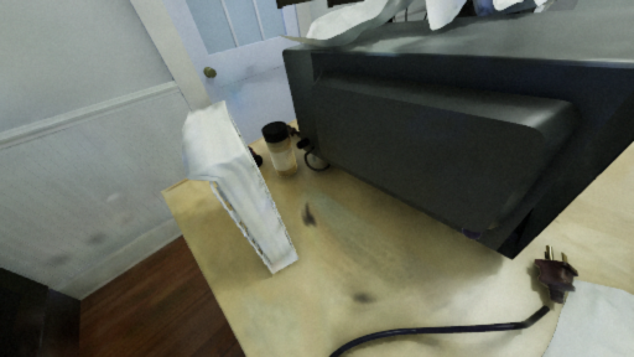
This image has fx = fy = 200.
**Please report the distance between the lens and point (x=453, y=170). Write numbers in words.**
one hundred eighty-three millimetres

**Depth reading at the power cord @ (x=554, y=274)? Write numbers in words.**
two hundred millimetres

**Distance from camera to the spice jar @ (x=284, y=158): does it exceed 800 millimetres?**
no

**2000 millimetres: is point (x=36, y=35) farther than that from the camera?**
no

